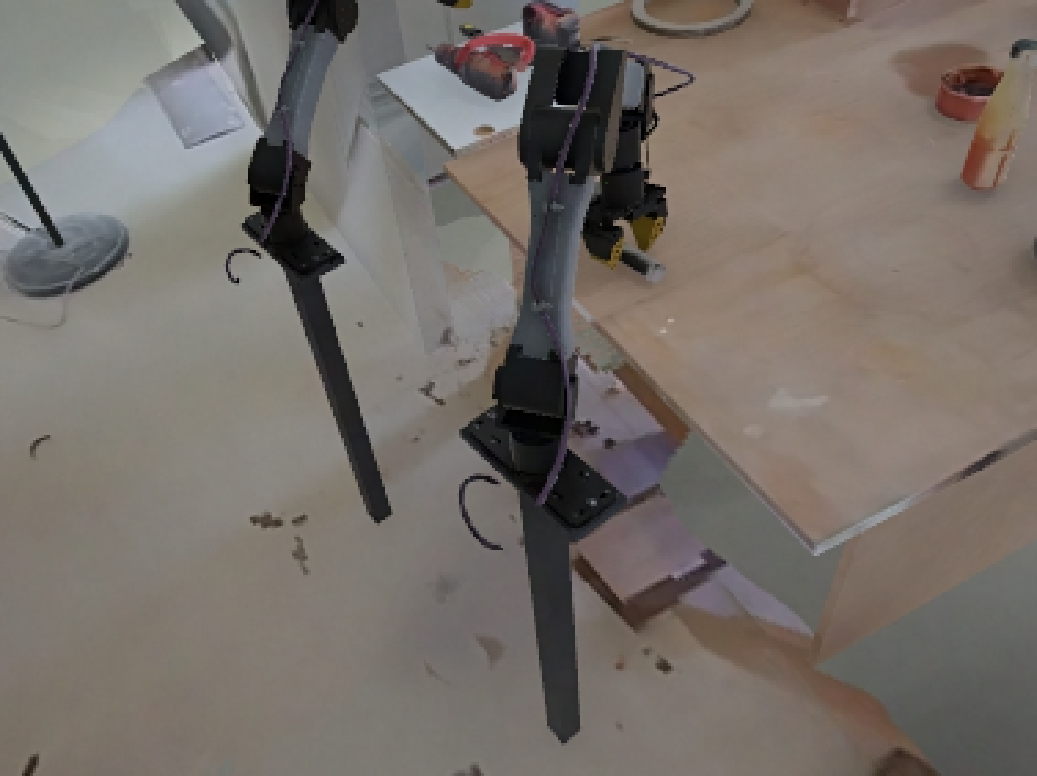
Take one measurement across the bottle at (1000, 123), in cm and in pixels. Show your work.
True span ≈ 17.2 cm
Endpoints: (976, 189), (1022, 69)
Span in pixels = √((1022 − 976)² + (189 − 69)²) = 129 px
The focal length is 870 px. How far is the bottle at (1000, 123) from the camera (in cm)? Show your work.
Distance from the camera = focal length × true span ÷ span in pixels = 870 × 17.2 ÷ 129 = 116.0 cm
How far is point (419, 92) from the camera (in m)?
1.670
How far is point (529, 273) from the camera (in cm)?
92.4
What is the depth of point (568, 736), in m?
1.550
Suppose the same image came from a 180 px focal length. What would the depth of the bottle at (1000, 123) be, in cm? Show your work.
Distance from the camera = focal length × true span ÷ span in pixels = 180 × 17.2 ÷ 129 = 24.0 cm
